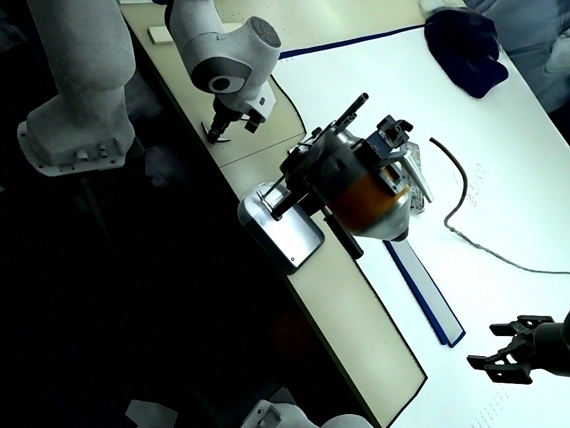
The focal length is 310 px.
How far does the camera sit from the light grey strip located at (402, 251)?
The light grey strip located at (402, 251) sits about 96.6 cm away.

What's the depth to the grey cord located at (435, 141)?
It's about 50.3 cm away.

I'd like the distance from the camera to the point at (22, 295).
I'd say 121.9 cm.

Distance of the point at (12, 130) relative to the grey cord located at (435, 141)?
About 172.4 cm, straight-line.

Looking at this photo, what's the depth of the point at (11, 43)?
Approximately 149.4 cm.

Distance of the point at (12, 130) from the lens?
138.9 cm from the camera.

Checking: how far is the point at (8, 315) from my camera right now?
It's about 118.4 cm away.

